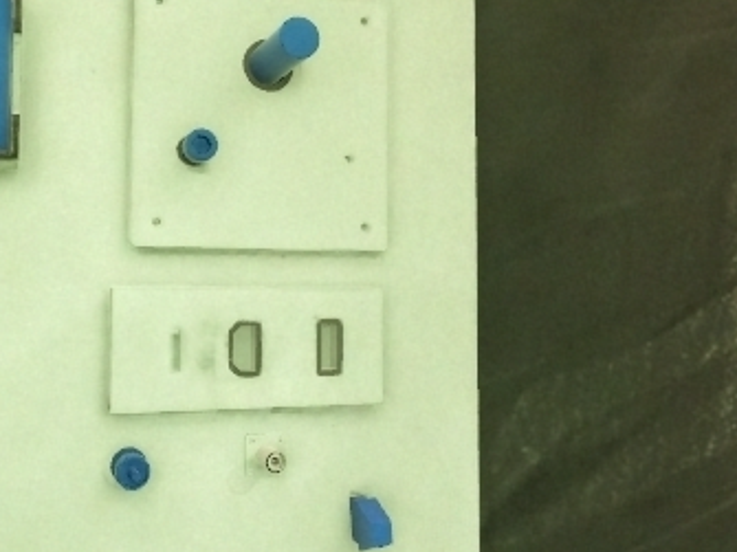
[request] What's the length of the vector from the small blue block seen at [372, 533] to the blue peg seen at [282, 49]?
[A] 194 mm
[B] 93 mm
[reply] [A] 194 mm
[request] I'm trying to tell which is farther from the camera, the blue peg seen at [282, 49] or the point at [408, 372].
[A] the blue peg seen at [282, 49]
[B] the point at [408, 372]
[reply] [B] the point at [408, 372]
[request] What's the distance to the small blue block seen at [372, 533] from the camera position?
[A] 349 mm
[B] 765 mm
[C] 160 mm
[reply] [A] 349 mm
